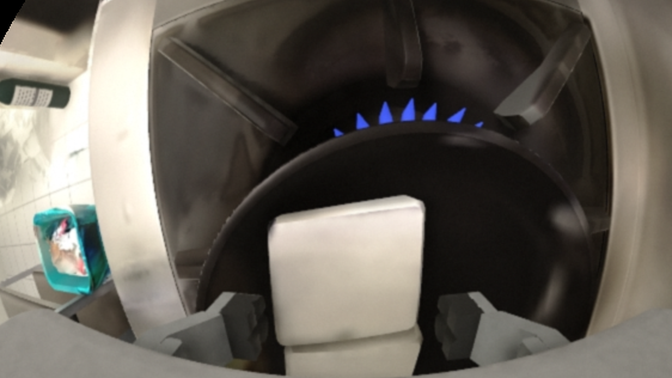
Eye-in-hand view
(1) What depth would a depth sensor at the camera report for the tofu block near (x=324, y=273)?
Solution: roughly 8.8 cm
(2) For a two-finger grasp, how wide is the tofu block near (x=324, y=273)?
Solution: roughly 5.2 cm
